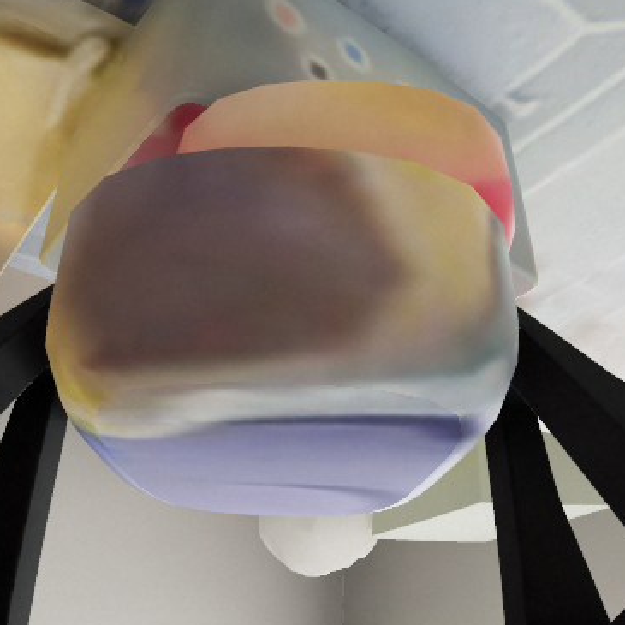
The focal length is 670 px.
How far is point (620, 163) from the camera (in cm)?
26.6
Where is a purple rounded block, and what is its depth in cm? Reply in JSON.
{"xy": [399, 278], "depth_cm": 7.1}
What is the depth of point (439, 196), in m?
0.079
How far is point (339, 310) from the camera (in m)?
0.071
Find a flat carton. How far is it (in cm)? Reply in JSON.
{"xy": [4, 81], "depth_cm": 21.5}
